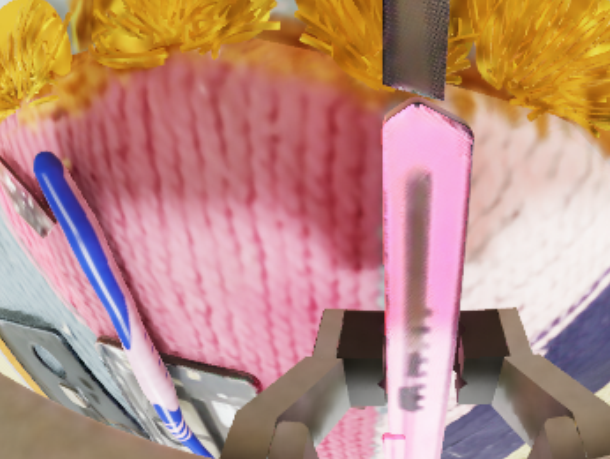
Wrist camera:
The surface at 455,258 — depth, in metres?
approximately 0.071 metres
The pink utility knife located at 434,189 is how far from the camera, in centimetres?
approximately 6.5 centimetres
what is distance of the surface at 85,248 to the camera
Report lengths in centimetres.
approximately 11.7 centimetres
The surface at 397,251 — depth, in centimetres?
approximately 7.3 centimetres
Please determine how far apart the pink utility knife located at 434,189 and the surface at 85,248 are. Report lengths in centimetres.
approximately 10.9 centimetres
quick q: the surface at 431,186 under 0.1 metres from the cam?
yes
